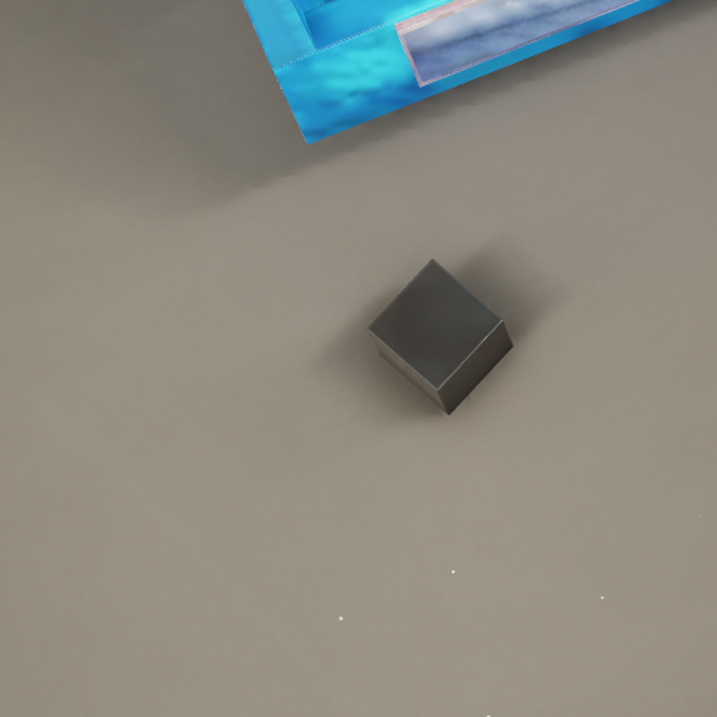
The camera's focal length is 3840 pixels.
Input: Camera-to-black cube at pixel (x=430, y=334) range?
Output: 1.36 m
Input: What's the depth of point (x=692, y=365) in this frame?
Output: 1.38 m
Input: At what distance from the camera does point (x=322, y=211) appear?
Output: 1.41 m
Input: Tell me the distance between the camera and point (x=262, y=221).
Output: 1.42 m
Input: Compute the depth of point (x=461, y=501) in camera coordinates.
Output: 1.38 m
